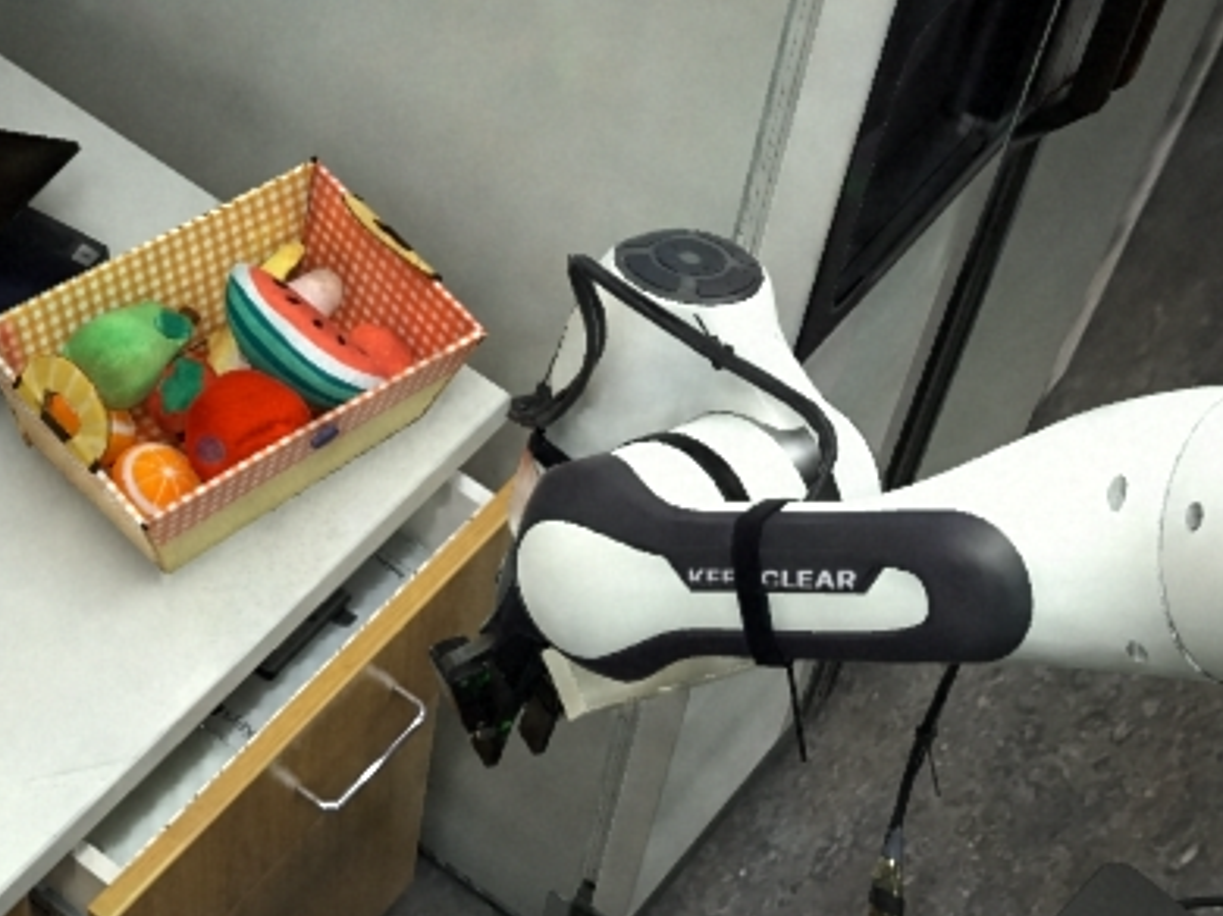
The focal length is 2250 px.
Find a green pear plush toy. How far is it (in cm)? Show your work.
Location: (123, 340)
Edge pixels: (109, 310), (162, 370)
Apparent size = sqrt((162 - 109)**2 + (370 - 310)**2) = 80 px
Actual size ~ 5.0 cm
Distance = focal length * actual size / apparent size = 2250 * 5.0 / 80 = 140.6 cm
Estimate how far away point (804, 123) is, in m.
1.30
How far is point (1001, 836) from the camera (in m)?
2.40
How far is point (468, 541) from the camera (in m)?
1.51
